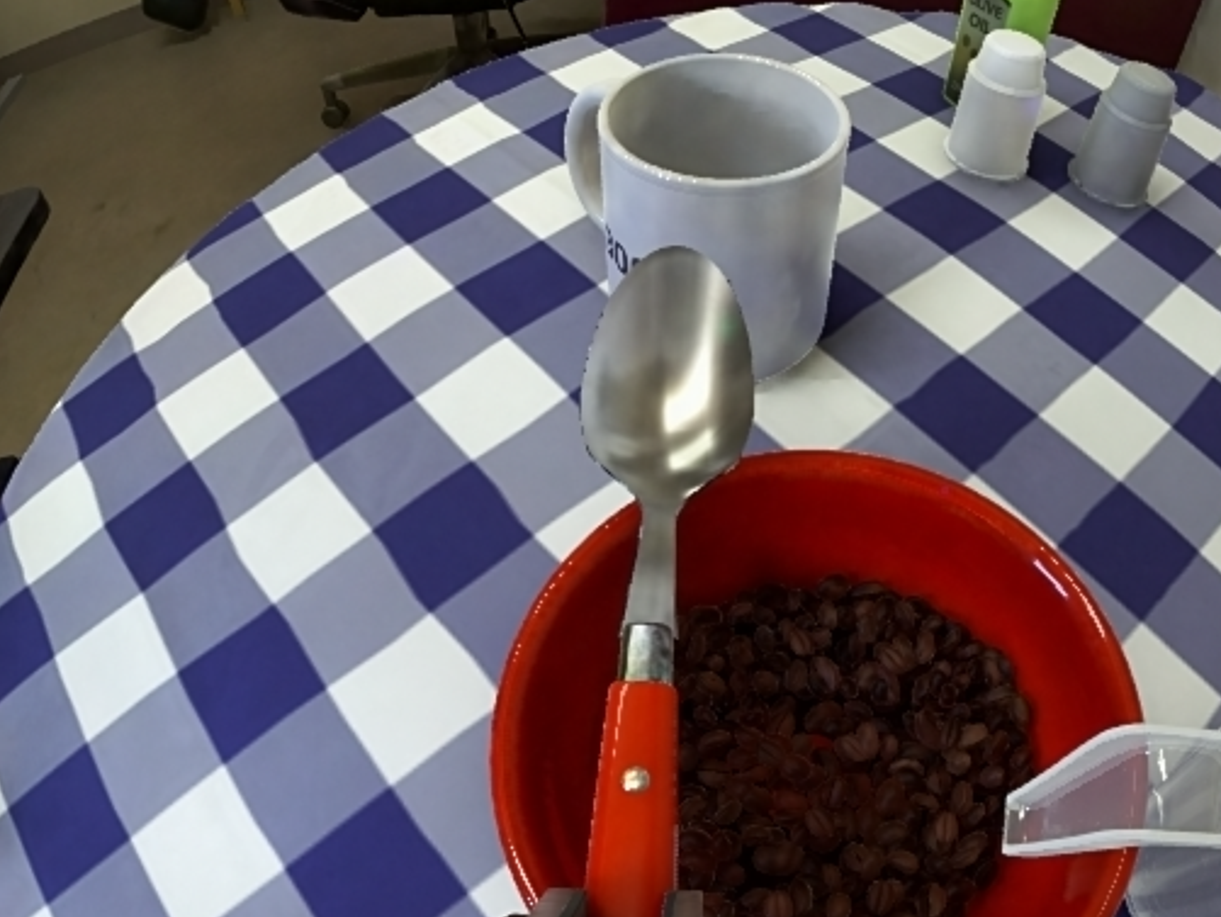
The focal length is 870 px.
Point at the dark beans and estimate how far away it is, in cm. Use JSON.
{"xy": [835, 723], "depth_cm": 24.5}
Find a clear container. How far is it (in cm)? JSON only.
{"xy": [1197, 908], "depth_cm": 18.5}
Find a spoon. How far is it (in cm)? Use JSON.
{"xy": [655, 426], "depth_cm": 20.6}
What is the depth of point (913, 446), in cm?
31.2
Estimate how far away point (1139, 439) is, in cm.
31.9
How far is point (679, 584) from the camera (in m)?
0.253
